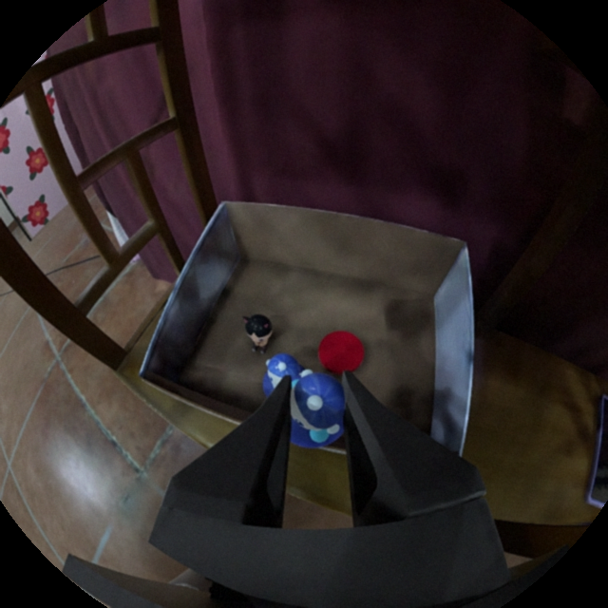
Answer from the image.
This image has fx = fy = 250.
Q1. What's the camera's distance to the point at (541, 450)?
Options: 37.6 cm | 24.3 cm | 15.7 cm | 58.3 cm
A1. 15.7 cm

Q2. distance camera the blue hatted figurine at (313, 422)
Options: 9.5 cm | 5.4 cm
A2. 9.5 cm

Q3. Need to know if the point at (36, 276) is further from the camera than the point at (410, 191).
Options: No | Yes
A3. No

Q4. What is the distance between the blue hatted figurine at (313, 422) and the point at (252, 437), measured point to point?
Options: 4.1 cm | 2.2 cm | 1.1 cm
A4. 4.1 cm

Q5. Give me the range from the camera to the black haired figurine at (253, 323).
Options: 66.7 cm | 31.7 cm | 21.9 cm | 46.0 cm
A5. 21.9 cm

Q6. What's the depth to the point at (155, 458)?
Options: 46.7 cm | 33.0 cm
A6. 46.7 cm

